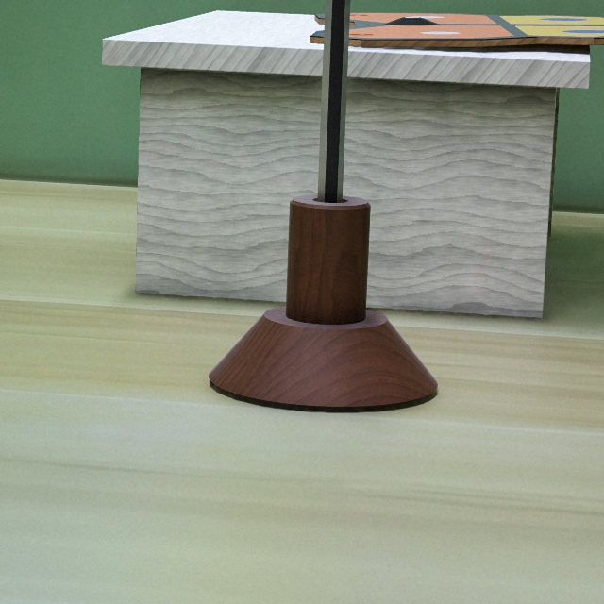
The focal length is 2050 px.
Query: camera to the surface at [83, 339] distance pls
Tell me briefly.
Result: Roughly 72.3 cm from the viewpoint.
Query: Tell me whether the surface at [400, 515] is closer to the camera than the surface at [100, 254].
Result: yes
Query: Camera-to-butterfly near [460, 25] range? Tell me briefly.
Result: Depth: 87.7 cm.
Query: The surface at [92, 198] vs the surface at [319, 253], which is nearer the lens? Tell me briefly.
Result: The surface at [319, 253], it seems.
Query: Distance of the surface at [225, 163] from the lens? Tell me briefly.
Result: It's about 79.4 cm away.
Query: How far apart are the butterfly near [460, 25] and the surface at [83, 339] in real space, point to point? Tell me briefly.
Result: 24.9 cm or so.
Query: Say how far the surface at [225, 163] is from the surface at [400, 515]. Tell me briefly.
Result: Just about 29.5 cm.
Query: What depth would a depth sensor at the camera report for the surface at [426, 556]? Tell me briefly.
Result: It's 49.3 cm away.
